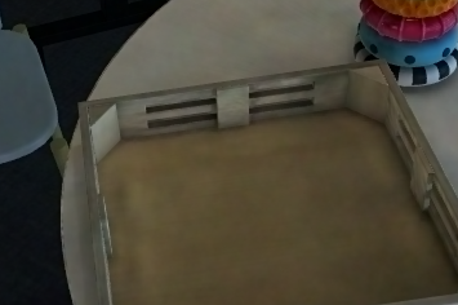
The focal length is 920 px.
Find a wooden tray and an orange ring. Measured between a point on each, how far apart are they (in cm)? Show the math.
Wooden tray: pixel (319, 233), depth: about 79.8 cm
Orange ring: pixel (426, 3), depth: about 87.7 cm
Difference in the image plane: about 23.6 cm
Depth difference = 87.7 - 79.8 = 7.9 cm
Straight-line distance = sqrt(difference in the image plane^2 + depth difference^2) = sqrt(23.6^2 + 7.9^2) = 24.9 cm
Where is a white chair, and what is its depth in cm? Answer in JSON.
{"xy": [7, 98], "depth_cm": 194.2}
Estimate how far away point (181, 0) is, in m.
1.097
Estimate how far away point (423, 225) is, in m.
0.792
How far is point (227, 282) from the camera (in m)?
0.769
